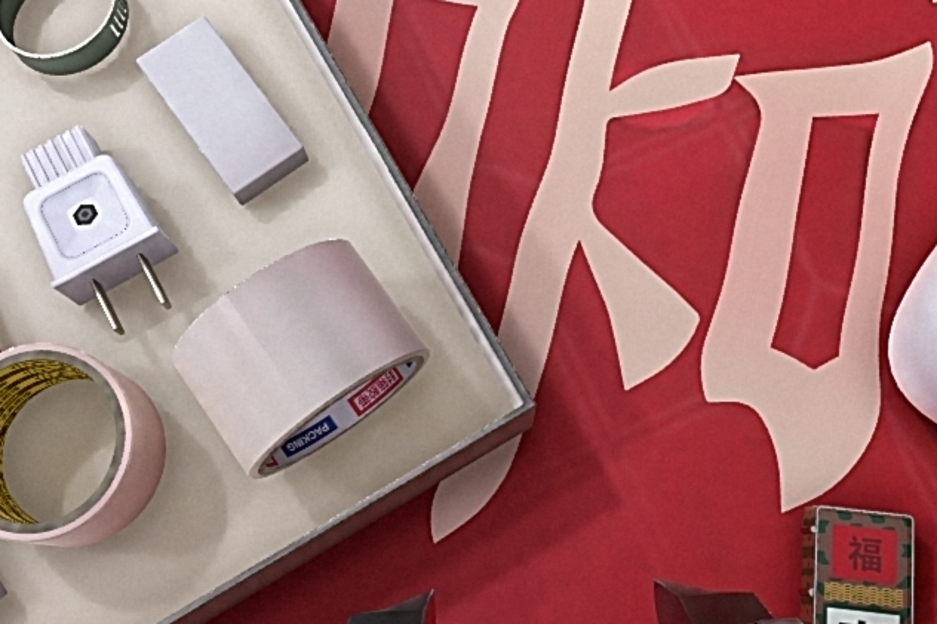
Q1. Measure the width of the large white tape roll located at (294,375) from the image. Give it in cm. Round it.
A1. about 5 centimeters

Q2. Taking depth into account, what's the distance between the large white tape roll located at (294,375) and the white power plug located at (63,206) (cm)? Round it.
A2. about 9 centimeters

Q3. What's the range from the camera to the large white tape roll located at (294,375) (cm)? Round it.
A3. about 26 centimeters

Q4. At what distance from the camera does the white power plug located at (63,206) appear (cm)? Round it.
A4. about 31 centimeters

